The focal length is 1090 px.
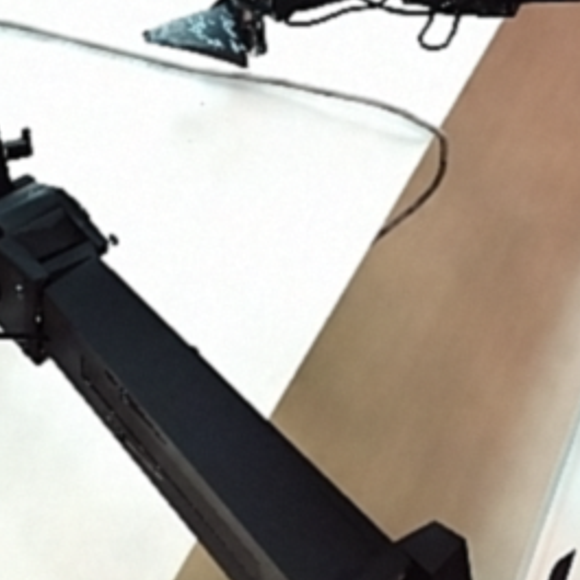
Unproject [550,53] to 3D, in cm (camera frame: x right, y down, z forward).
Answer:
(54.6, -49.8, 229.5)

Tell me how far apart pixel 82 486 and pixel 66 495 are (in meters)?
0.012

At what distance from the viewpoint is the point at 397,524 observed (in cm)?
166.0

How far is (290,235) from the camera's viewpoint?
0.895m

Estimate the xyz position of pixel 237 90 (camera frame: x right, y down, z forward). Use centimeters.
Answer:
(-4.6, -17.5, 94.7)

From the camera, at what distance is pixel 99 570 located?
716mm

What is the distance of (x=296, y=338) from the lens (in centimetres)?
85.2

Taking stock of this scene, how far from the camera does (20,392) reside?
75.0 centimetres

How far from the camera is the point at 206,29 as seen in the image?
0.846 m

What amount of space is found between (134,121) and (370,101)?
216 mm

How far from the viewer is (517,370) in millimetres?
1873

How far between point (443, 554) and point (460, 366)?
1420 mm

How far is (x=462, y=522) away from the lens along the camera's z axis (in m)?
1.703

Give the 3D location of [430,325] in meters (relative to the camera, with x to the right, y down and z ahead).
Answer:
(0.231, 0.056, 1.852)

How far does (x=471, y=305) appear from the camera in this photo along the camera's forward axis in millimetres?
1903
